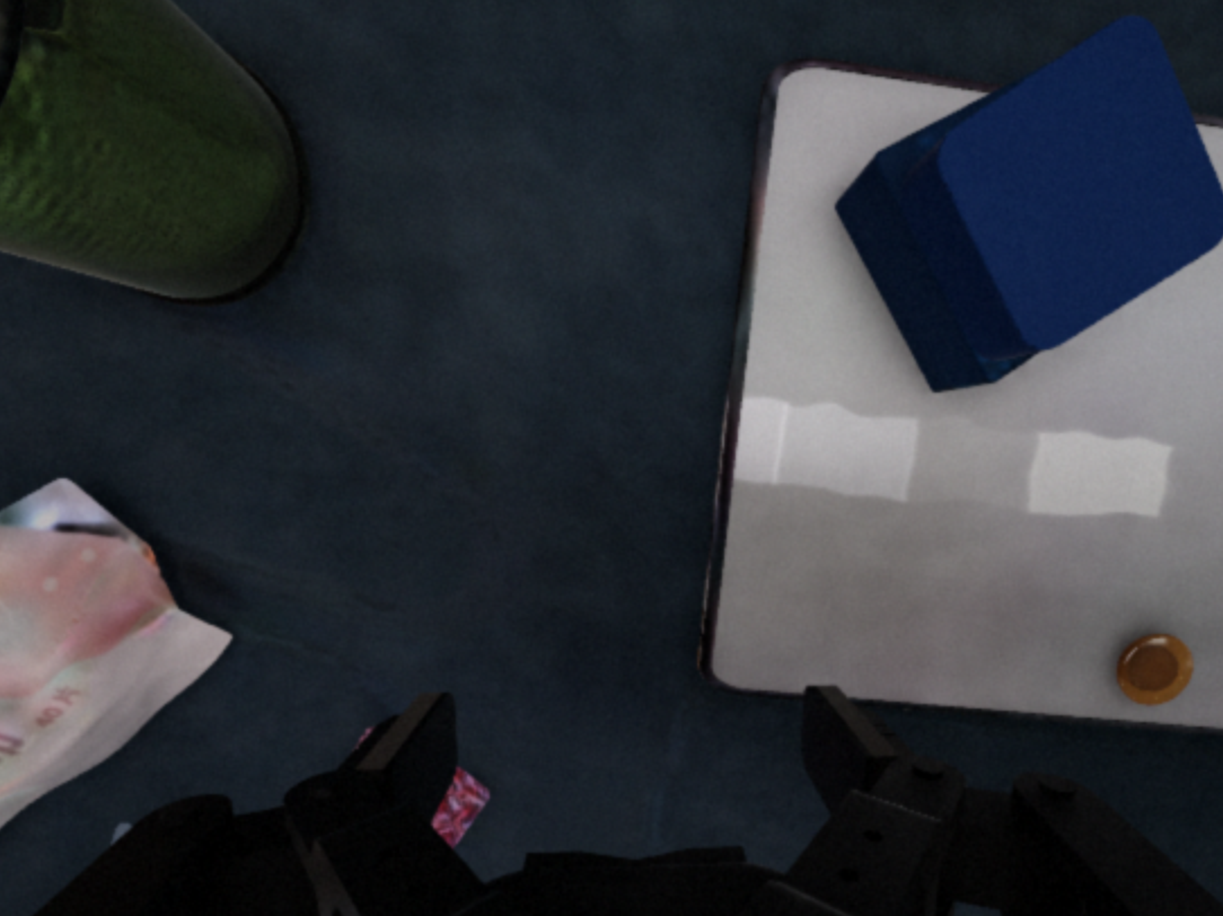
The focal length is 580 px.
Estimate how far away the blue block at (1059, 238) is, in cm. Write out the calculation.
Real size: about 7.3 cm
Edge pixels: (981, 98), (1103, 317)
Size in the image = sqrt((1103 - 981)^2 + (317 - 98)^2) = 251 px
Depth = focal length * real size / size in the image = 580 * 7.3 / 251 = 16.9 cm
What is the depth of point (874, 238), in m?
0.19
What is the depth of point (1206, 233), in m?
0.15
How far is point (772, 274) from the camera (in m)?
0.21
